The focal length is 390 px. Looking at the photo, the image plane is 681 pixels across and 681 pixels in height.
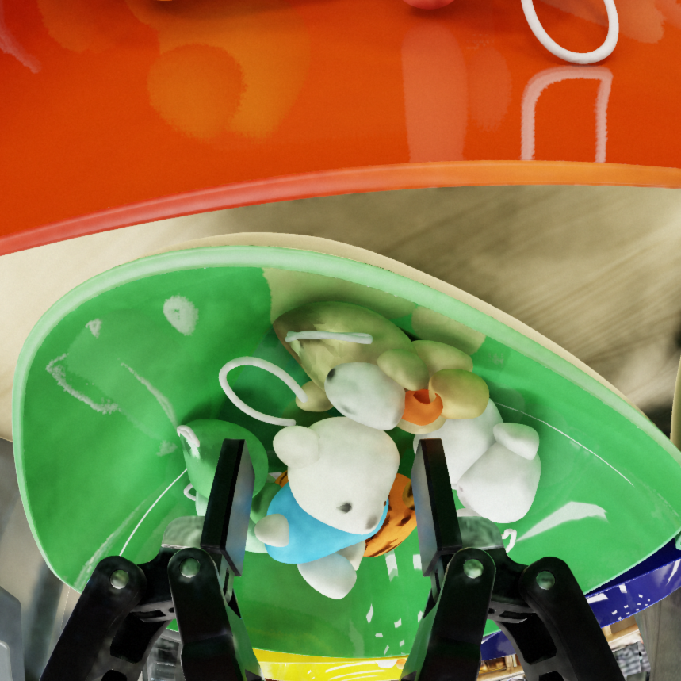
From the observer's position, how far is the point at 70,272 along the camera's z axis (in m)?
0.124

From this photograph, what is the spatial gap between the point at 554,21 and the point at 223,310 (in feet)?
0.353

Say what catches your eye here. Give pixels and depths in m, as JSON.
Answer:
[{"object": "toys", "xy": [526, 3], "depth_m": 0.043}, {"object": "plush toy", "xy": [399, 375], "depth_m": 0.106}]

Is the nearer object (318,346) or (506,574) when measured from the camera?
(506,574)

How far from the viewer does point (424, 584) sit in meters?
0.182

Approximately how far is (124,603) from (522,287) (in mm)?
155

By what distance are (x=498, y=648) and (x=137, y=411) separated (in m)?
0.333

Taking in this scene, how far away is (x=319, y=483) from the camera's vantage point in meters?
0.112

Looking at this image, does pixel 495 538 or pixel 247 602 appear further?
pixel 247 602

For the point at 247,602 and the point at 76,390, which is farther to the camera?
the point at 247,602

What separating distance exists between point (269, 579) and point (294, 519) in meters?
0.086

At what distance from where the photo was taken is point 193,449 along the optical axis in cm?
13.9

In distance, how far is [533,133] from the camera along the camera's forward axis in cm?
3.3

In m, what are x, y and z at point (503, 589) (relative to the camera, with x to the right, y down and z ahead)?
(0.040, 0.061, 0.078)

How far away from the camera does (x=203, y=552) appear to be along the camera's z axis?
81 millimetres

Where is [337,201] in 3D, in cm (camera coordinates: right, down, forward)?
(-0.1, -4.2, 11.4)

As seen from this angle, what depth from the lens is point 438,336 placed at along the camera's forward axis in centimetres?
12.8

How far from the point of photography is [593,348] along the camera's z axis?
148 mm
